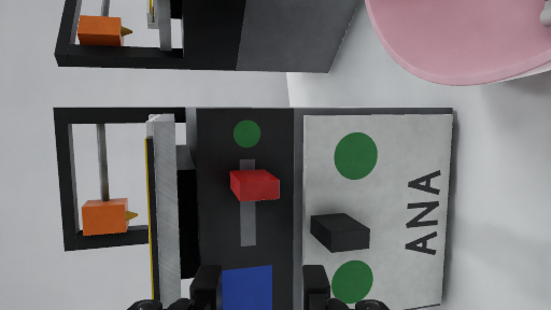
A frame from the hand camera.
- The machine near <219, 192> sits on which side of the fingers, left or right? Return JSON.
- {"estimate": "left"}
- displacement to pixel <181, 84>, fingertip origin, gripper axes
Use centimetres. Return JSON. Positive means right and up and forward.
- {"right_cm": -12.9, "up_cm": 9.8, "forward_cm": 41.2}
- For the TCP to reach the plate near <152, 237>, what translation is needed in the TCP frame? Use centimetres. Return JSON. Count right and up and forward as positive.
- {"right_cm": -5.5, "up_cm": 0.2, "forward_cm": 4.9}
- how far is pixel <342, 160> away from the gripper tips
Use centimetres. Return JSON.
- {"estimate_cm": 9.2}
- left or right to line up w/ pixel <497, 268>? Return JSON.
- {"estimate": "right"}
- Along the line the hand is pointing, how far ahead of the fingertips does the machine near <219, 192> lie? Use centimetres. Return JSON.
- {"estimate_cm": 6.1}
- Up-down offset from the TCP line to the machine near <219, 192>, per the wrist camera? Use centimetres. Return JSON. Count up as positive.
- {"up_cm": 2.2}
